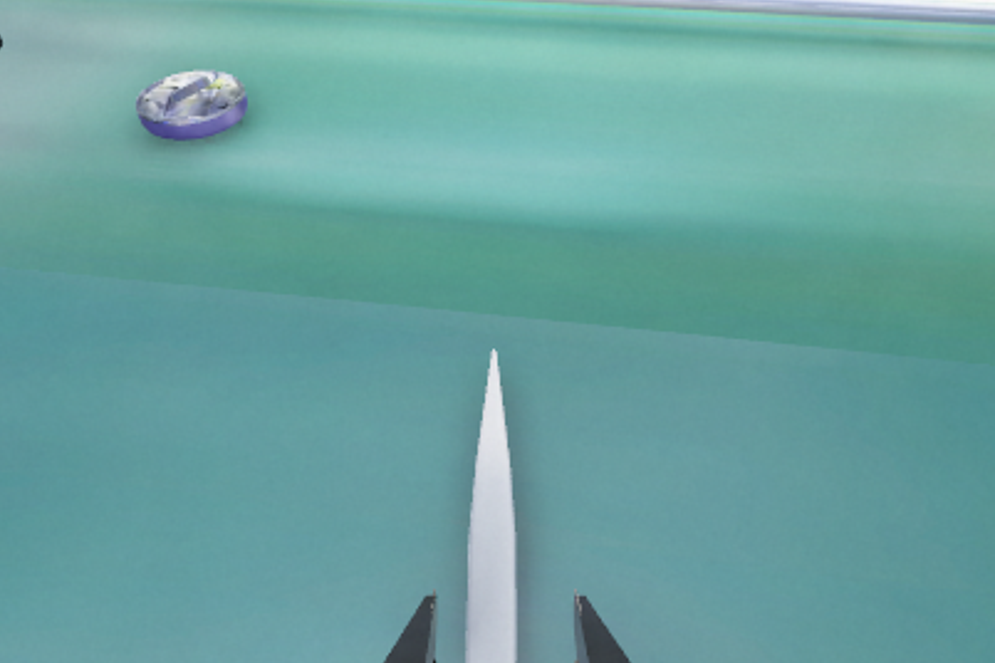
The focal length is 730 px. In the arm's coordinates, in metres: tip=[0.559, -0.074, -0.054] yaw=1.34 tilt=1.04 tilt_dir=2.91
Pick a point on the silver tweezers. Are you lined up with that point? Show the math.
Silver tweezers: pixel (498, 594)
Spot straight below the gripper: (500, 660)
Offset right in the image ≈ 0.000 m
Offset up in the image ≈ 0.012 m
Image right, in the arm's axes = (cos(yaw), sin(yaw)) = (cos(1.34), sin(1.34)) = (0.229, 0.973)
Image up, in the arm's axes = (-sin(yaw), cos(yaw)) = (-0.973, 0.229)
Move = offset right * image right + offset up * image up = 0.000 * (0.229, 0.973) + 0.012 * (-0.973, 0.229) = (-0.012, 0.003) m
Goal = tip + move = (0.559, -0.074) + (-0.012, 0.003) = (0.547, -0.071) m
Length of the move = sqrt((-0.012)^2 + 0.003^2) = 0.012 m
Lined up (within 0.02 m)? 0.012 < 0.02, so yes
